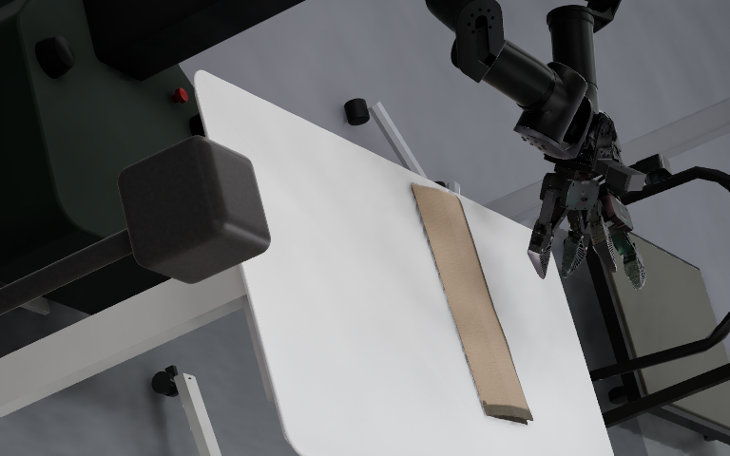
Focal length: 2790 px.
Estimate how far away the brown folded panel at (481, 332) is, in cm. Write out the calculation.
True size ≈ 40.3 cm
Opposite edges: (432, 187), (511, 420)
Apparent size = √((511 − 432)² + (420 − 187)²) = 246 px
Depth = focal length × true size ÷ apparent size = 2790 × 40.3 ÷ 246 = 457.1 cm
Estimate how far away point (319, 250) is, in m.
4.071
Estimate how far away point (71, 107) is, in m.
4.603
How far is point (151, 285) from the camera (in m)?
4.742
